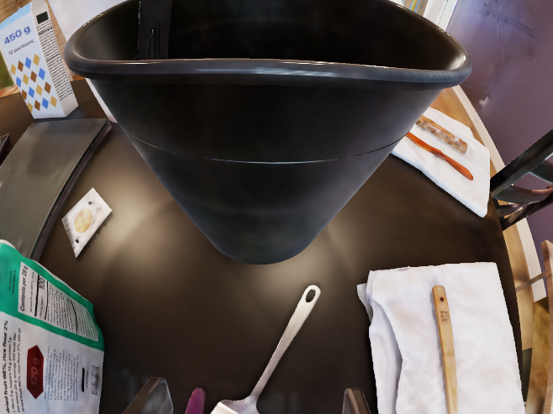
1. Tell me the up/down offset of the metal turner near (152, 7) relative to the end effector's line of sight in the wrist image. Answer in cm.
up by 24.2
2. With 8 cm more along my pointing direction, would I still be short of the metal slotted server near (248, 411)?
Yes.
3. Relative to where the hand is now, is the wooden spoon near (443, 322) left or right?
right
4. What's the spacing between the jaw tips and the spot at (104, 49) (cm)?
24.7
5. What left-right shift would put the TCP in line with the spot at (4, 305) (cm)?
left by 19.3
6. State the distance between the gripper fingertips and the spot at (71, 327). Answer in cm.
22.5
7. Determine if the end effector, advanced 10 cm along its pointing direction, would still be short of the wooden spoon.
Yes.
